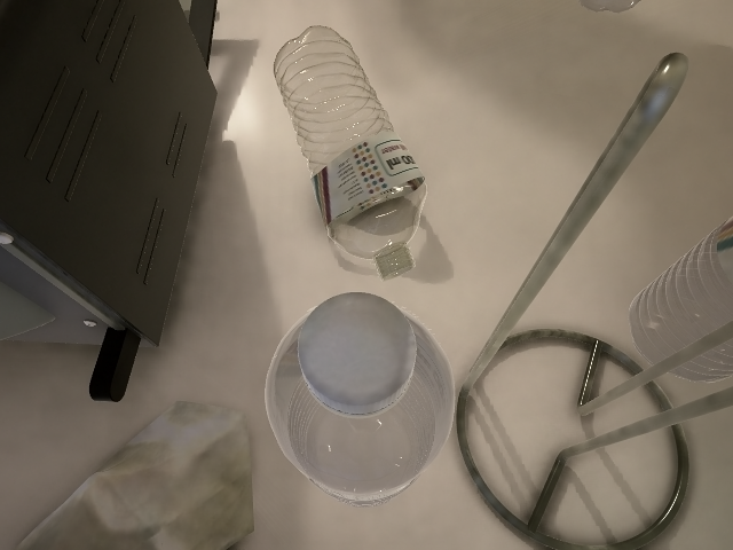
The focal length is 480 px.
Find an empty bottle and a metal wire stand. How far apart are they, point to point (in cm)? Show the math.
Empty bottle: pixel (368, 183), depth: about 33.0 cm
Metal wire stand: pixel (576, 213), depth: about 12.5 cm
Difference in the image plane: about 5.7 cm
Depth difference = 33.0 - 12.5 = 20.5 cm
Straight-line distance = sqrt(difference in the image plane^2 + depth difference^2) = sqrt(5.7^2 + 20.5^2) = 21.3 cm
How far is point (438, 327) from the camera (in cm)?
32.1
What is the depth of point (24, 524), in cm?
28.8
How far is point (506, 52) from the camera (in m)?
0.433
